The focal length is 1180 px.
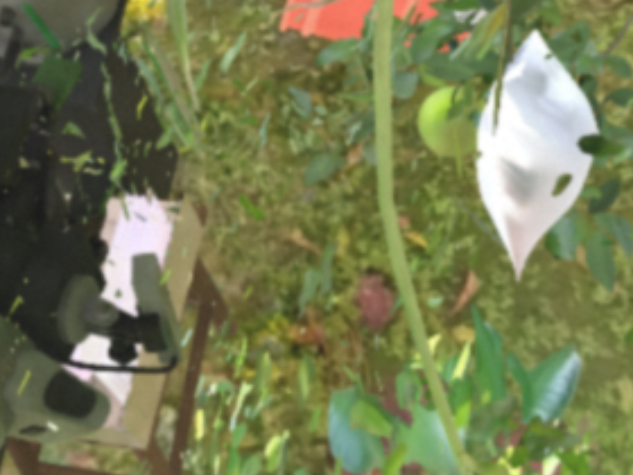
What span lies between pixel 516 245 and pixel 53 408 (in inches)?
12.93

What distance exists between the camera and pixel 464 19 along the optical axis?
1.040 metres

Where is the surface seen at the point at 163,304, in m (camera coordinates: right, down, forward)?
(-0.082, 0.036, 0.628)

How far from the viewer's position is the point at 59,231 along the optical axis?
656 millimetres

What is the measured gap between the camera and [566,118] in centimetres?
78.8

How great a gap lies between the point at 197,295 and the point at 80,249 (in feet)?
2.803

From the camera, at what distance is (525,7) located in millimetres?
758

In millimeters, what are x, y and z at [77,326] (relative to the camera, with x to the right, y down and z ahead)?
(-133, 50, 646)

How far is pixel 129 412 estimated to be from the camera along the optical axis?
116.5 cm

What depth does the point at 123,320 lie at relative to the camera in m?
0.642

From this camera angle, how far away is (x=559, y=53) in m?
0.967

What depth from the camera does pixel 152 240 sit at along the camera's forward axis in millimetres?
1205

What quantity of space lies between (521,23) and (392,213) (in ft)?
1.335

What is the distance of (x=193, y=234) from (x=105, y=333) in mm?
661

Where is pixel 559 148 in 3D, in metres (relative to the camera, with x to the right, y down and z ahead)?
(0.157, -0.058, 0.776)

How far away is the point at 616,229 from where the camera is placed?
1.036 meters

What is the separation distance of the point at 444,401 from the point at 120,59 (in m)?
0.982
